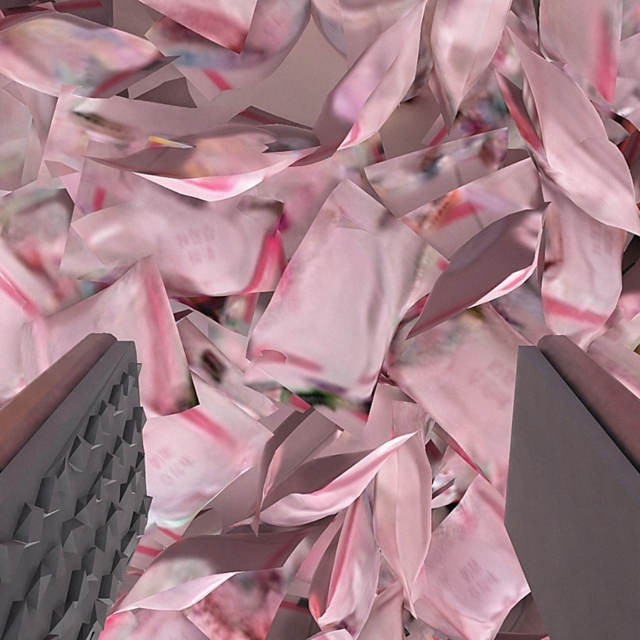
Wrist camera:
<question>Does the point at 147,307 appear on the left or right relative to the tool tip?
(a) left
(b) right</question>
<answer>a</answer>
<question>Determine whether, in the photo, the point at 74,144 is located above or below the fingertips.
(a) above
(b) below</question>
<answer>a</answer>
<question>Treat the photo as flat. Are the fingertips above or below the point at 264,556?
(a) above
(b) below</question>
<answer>a</answer>
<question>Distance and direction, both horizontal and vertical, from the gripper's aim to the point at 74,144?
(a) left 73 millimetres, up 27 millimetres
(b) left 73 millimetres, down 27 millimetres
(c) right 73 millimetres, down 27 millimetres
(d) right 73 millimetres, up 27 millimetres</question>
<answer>a</answer>
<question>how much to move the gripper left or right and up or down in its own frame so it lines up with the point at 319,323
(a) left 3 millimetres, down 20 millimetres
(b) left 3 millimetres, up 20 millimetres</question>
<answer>a</answer>
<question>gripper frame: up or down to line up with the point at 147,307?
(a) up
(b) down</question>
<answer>b</answer>
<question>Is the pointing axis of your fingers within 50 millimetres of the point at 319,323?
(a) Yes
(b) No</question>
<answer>a</answer>
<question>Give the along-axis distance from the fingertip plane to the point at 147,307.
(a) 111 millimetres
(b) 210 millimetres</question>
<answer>a</answer>
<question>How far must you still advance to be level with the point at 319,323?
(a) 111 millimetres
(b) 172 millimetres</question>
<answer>a</answer>
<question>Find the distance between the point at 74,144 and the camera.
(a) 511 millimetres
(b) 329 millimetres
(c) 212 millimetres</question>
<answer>c</answer>
